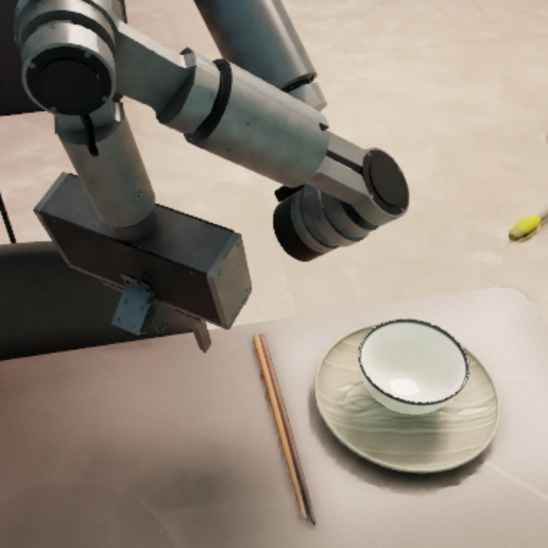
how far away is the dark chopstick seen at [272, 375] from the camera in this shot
748 millimetres.
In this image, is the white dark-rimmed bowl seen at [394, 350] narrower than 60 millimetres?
No.
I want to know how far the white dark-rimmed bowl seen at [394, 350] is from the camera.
745 millimetres.
